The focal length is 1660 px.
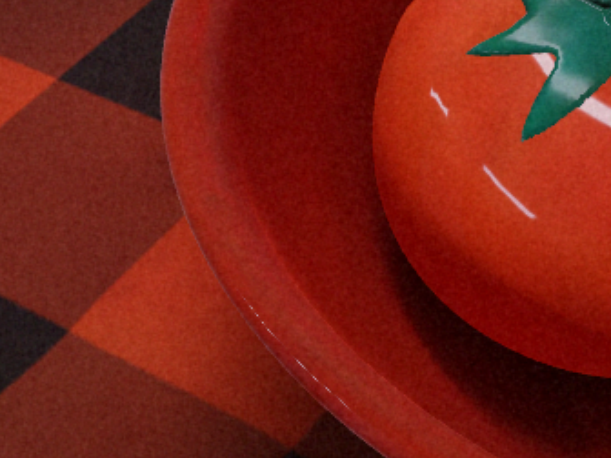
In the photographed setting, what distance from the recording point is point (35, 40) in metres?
0.278

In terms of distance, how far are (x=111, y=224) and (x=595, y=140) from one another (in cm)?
9.0

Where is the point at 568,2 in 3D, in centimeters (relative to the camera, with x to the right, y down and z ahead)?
(2.9, -2.5, 18.0)

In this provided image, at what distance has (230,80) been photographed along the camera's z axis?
17.7 cm

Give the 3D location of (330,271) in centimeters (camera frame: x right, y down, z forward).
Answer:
(0.3, 0.5, 18.8)

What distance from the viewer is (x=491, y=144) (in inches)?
6.96

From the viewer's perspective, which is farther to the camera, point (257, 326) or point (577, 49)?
point (577, 49)

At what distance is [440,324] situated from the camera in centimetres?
20.4

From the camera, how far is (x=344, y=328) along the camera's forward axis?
18.1 centimetres

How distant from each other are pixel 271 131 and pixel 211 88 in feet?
0.056

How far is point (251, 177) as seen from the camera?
173 mm

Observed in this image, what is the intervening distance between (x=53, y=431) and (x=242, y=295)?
0.248ft

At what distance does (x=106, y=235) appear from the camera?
24.1cm

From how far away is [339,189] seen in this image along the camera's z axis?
200mm

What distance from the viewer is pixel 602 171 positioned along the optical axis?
174 millimetres

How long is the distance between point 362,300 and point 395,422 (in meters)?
0.059

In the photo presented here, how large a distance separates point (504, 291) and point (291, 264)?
2.4 centimetres

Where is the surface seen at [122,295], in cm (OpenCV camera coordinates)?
(-2.5, 0.9, 23.1)

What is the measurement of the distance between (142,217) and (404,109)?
0.068 m
